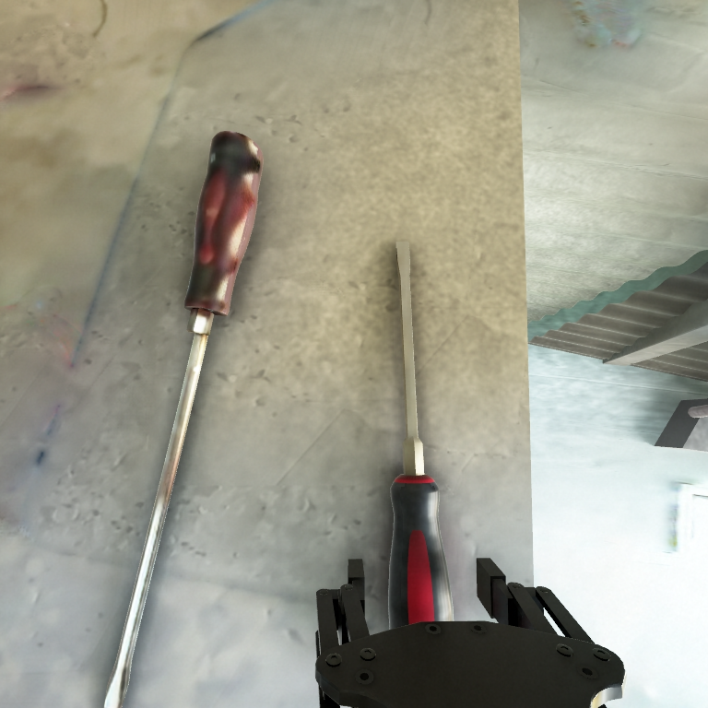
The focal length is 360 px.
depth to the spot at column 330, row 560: 197 mm
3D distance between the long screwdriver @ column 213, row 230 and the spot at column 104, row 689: 239 mm
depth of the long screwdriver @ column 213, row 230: 196 mm
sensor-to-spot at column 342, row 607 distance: 140 mm
